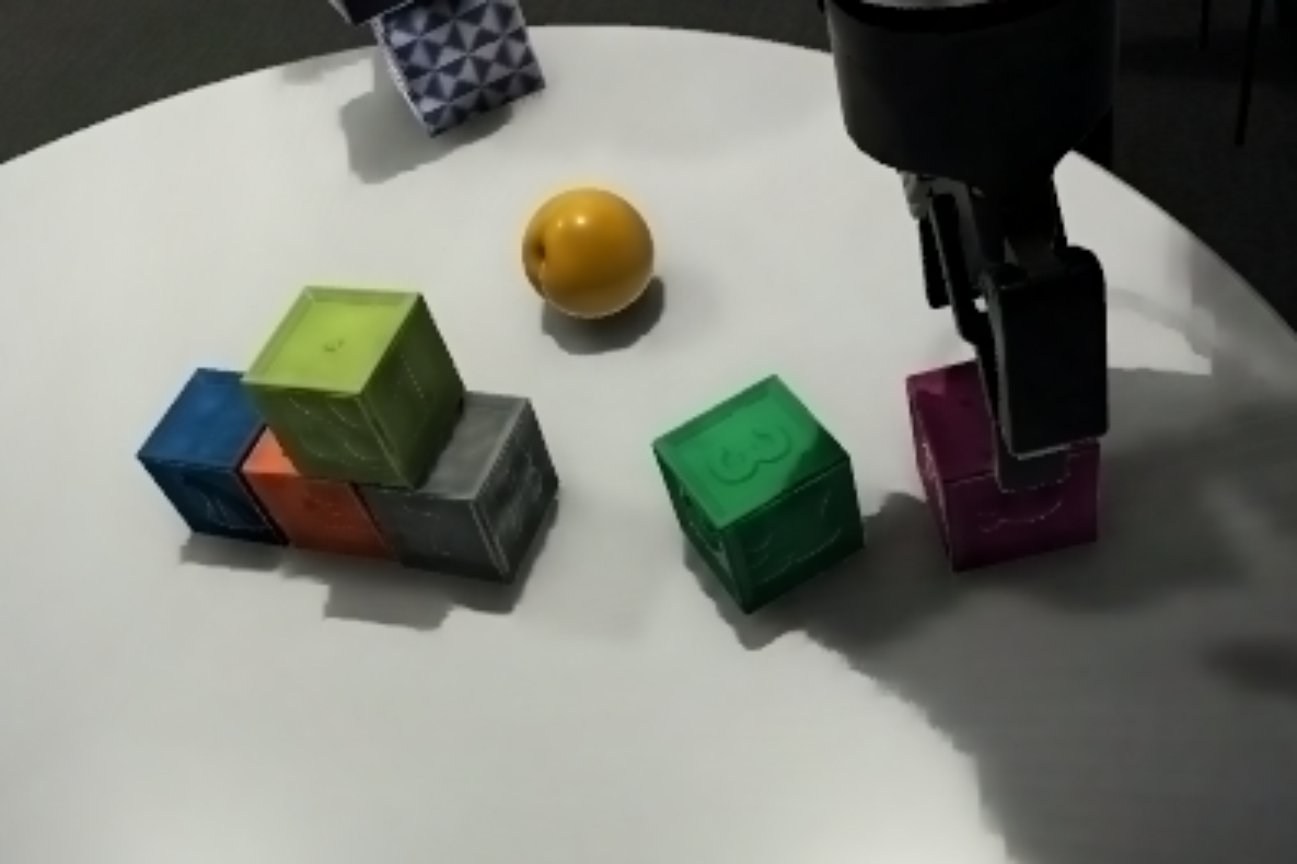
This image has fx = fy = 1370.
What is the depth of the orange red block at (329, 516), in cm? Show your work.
Real size ≈ 7.4 cm
Opposite edges: (243, 463), (396, 558)
Apparent size = √((396 − 243)² + (558 − 463)²) = 180 px
Depth = focal length × real size / apparent size = 1370 × 7.4 / 180 = 56.3 cm
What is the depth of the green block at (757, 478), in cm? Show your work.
Real size ≈ 7.3 cm
Opposite edges: (716, 407), (814, 575)
Apparent size = √((814 − 716)² + (575 − 407)²) = 194 px
Depth = focal length × real size / apparent size = 1370 × 7.3 / 194 = 51.6 cm
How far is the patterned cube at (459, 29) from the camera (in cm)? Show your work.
Real size ≈ 7.9 cm
Opposite edges: (387, 62), (518, 3)
Apparent size = √((518 − 387)² + (62 − 3)²) = 144 px
Depth = focal length × real size / apparent size = 1370 × 7.9 / 144 = 75.2 cm
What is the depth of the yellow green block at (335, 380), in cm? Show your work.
Real size ≈ 8.6 cm
Opposite edges: (246, 370), (462, 396)
Apparent size = √((462 − 246)² + (396 − 370)²) = 218 px
Depth = focal length × real size / apparent size = 1370 × 8.6 / 218 = 54.0 cm
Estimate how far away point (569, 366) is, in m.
0.632
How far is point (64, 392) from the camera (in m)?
0.719
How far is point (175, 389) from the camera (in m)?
0.697
